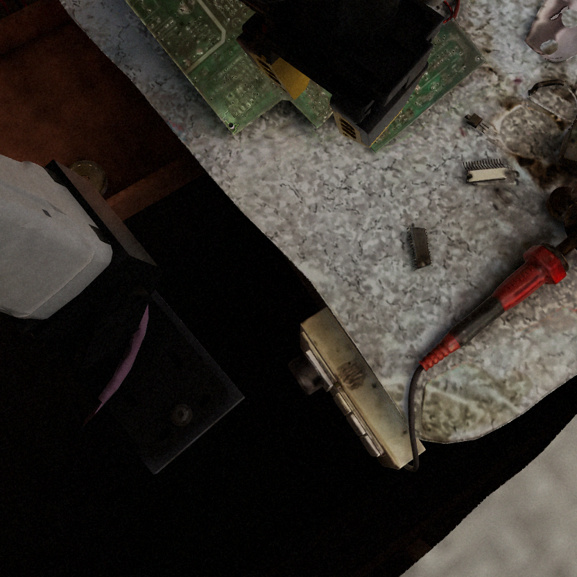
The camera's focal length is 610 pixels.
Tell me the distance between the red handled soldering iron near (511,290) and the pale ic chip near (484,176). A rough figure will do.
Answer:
about 10 centimeters
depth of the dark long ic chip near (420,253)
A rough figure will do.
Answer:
about 46 centimeters
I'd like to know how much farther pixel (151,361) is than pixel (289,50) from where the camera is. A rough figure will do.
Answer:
about 12 centimeters
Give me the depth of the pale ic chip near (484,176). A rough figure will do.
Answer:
about 48 centimeters
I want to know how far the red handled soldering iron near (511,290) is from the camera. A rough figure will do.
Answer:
about 43 centimeters
